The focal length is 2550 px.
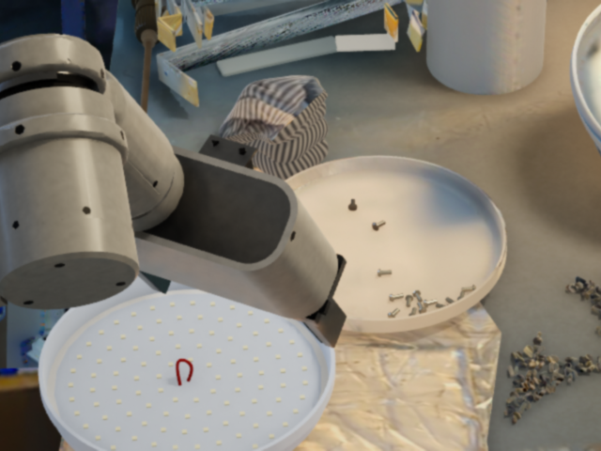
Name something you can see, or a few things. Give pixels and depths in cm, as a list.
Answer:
- bent bracket (173, 23): 173.1 cm

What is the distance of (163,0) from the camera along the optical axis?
5.870ft

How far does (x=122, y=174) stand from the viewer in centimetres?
107.6

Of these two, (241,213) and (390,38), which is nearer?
(241,213)

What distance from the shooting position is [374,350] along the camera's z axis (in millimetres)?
1561

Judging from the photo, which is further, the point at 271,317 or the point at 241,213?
the point at 271,317

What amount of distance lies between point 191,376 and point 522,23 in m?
0.387

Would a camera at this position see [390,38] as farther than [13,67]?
Yes

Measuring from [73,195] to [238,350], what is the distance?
0.503m

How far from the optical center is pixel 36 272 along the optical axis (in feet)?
3.428

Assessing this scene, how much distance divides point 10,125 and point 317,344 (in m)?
0.515

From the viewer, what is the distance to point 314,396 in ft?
4.945

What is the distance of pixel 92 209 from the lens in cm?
104.9

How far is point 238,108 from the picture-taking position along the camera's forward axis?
5.561 ft

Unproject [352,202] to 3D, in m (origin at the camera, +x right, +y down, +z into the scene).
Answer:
(0.034, -0.015, 1.657)

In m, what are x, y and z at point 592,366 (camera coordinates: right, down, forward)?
(0.178, 0.086, 1.552)

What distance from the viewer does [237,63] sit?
5.918ft

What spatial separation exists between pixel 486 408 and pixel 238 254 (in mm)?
365
